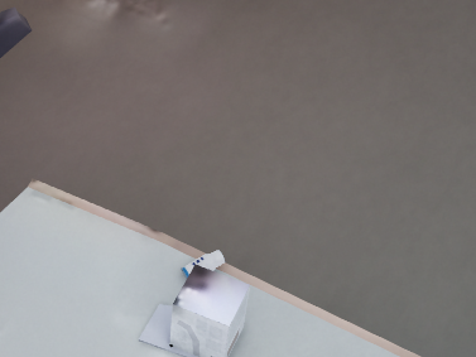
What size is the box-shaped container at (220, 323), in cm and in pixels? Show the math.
Physical size ≈ 20.9 cm
Edges: (192, 354), (224, 275)
Size in pixels = sqrt((224 - 192)^2 + (354 - 275)^2) = 85 px
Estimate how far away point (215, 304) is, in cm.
246.3
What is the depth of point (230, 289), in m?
2.49
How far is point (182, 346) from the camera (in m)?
2.56
